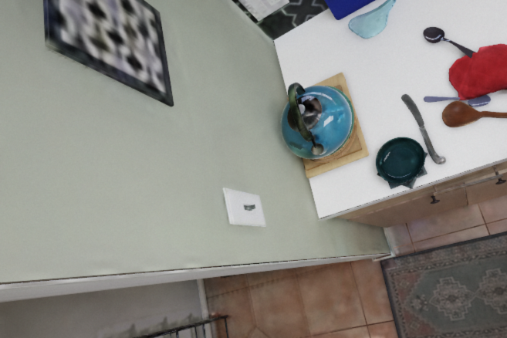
Q1. How wide should I open the fingers to get around the teal kettle near [309, 142]?
A1. about 7.8 inches

Q2. how wide the dark green dish near [392, 156] is?
A2. about 5.0 inches

Q3. I need the actual distance from the round mat near [343, 151] to the red towel near [472, 81], not the on-screen one.
A3. about 14.9 inches

